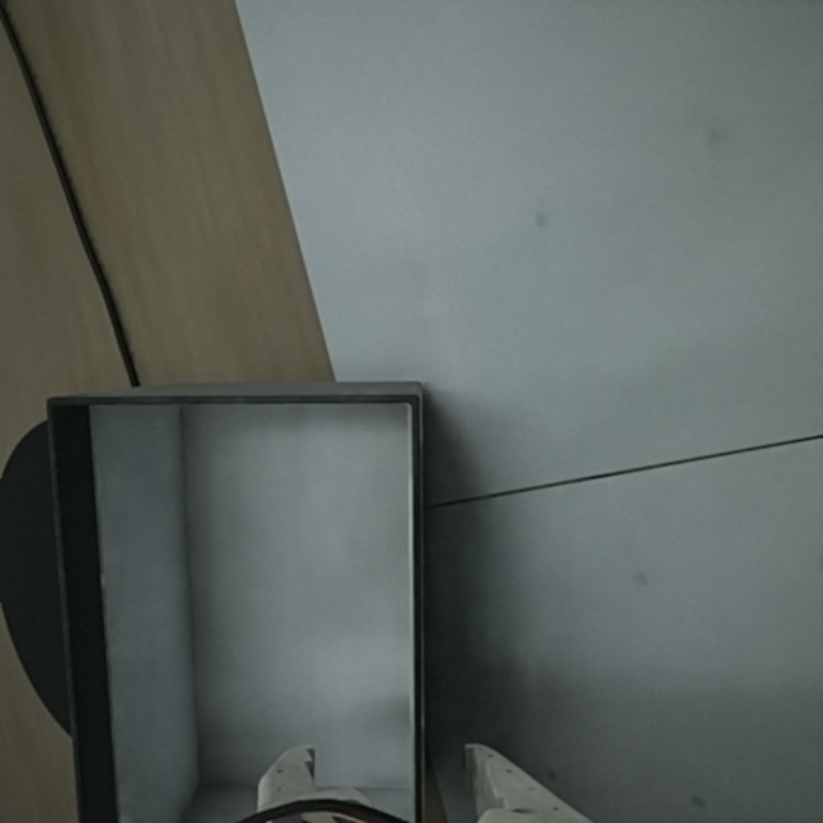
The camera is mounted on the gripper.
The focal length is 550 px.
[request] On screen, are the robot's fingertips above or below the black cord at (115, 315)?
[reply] below
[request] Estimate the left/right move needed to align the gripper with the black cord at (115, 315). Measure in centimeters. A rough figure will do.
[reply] left 14 centimeters
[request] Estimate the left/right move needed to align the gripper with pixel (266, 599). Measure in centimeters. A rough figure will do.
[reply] left 5 centimeters
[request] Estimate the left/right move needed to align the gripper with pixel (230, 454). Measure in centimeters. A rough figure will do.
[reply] left 6 centimeters
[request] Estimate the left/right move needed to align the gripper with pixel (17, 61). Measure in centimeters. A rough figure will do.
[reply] left 20 centimeters
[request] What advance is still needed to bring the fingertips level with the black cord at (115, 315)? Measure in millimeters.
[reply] ~74 millimeters
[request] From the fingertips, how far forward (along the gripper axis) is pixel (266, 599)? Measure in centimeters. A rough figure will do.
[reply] ~2 centimeters
